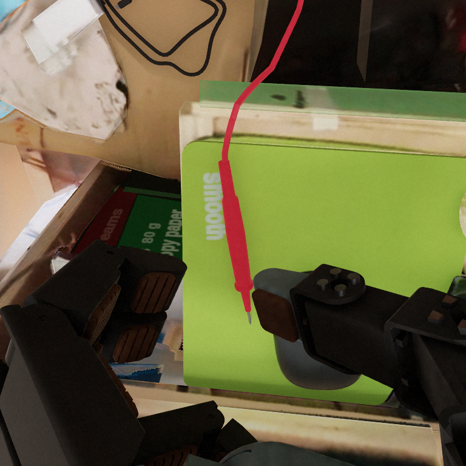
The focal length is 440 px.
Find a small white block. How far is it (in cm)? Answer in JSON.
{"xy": [74, 19], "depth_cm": 37.5}
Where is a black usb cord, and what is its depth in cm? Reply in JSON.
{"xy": [133, 43], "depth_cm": 43.9}
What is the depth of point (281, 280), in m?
0.163
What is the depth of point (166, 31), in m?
0.432
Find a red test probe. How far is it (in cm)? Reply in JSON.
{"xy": [236, 244], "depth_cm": 24.7}
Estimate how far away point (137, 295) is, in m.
0.159
